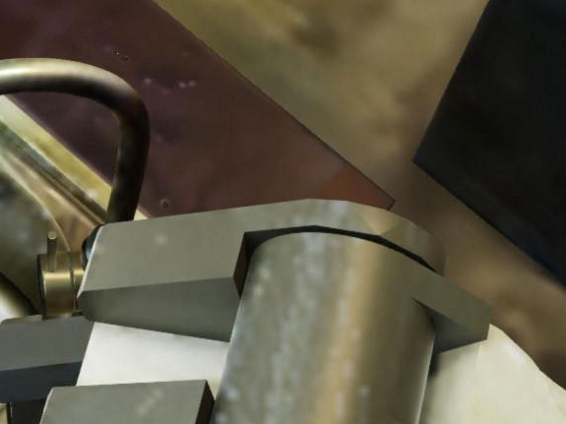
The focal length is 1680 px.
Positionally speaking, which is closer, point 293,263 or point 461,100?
point 293,263

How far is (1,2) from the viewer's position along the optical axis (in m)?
1.116

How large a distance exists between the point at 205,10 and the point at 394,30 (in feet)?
0.771

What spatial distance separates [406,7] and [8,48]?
1.064m

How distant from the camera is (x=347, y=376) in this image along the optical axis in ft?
1.605

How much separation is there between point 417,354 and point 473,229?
1483 millimetres

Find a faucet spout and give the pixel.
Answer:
(111, 90)

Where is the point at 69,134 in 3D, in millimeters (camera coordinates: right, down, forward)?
(-138, -50, 1082)

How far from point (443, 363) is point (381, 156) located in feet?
4.832

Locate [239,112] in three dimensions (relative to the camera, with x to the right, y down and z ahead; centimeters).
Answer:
(-2.9, -6.5, 110.8)

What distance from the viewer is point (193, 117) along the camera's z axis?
3.612ft

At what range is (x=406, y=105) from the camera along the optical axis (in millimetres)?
2040

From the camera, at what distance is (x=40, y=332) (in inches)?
29.41

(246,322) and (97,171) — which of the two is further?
(97,171)

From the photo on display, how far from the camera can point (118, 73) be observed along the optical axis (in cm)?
110.7

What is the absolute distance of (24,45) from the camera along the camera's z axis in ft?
3.625

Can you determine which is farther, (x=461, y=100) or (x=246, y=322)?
(x=461, y=100)

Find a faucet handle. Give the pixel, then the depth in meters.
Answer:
(51, 298), 0.992 meters

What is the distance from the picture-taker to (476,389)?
0.520 metres
